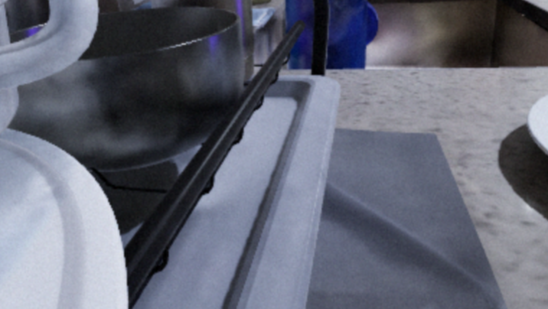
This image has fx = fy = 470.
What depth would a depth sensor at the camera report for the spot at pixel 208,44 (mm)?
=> 154 millimetres from the camera.
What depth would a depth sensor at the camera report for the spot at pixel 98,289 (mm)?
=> 69 millimetres from the camera.
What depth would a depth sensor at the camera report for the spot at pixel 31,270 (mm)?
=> 77 millimetres from the camera.
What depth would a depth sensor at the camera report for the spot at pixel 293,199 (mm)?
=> 171 millimetres from the camera.
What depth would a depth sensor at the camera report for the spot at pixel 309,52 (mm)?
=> 545 millimetres from the camera.
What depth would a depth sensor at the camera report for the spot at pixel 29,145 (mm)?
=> 125 millimetres from the camera.
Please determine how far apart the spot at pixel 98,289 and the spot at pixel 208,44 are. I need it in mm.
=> Estimated: 102 millimetres.
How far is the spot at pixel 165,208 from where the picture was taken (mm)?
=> The spot at pixel 165,208 sits about 107 millimetres away.
